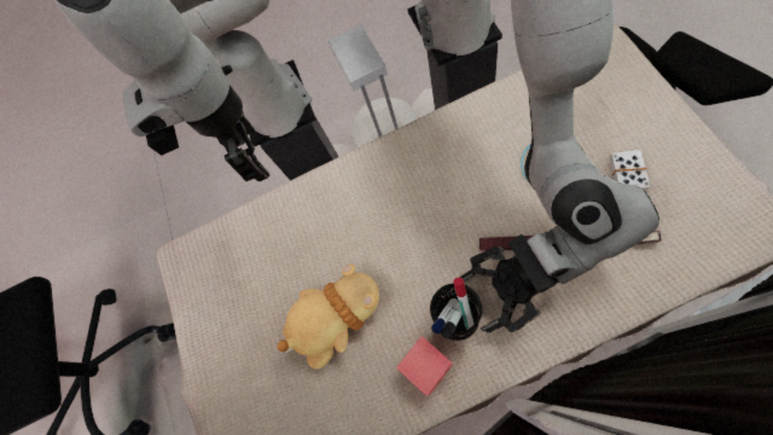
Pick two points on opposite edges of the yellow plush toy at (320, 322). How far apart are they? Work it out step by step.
Physical span: about 18.1 cm
Endpoints: (299, 352), (358, 272)
Apparent span = sqrt((358 - 299)^2 + (352 - 272)^2) = 99 px
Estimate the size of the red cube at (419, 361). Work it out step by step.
Physical span: about 7.4 cm
Endpoints: (407, 352), (442, 380)
Apparent span = sqrt((442 - 407)^2 + (380 - 352)^2) = 45 px
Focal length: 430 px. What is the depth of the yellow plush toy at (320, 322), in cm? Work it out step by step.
Depth = focal length * physical span / apparent span = 430 * 18.1 / 99 = 78.6 cm
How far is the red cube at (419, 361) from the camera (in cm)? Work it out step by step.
Depth = focal length * physical span / apparent span = 430 * 7.4 / 45 = 70.7 cm
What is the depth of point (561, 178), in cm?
62.2
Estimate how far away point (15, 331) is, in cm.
128.0
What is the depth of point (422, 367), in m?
0.739
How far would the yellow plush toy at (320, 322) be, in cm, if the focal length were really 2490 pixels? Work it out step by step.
Depth = focal length * physical span / apparent span = 2490 * 18.1 / 99 = 455.2 cm
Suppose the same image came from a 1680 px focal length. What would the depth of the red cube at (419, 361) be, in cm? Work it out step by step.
Depth = focal length * physical span / apparent span = 1680 * 7.4 / 45 = 276.3 cm
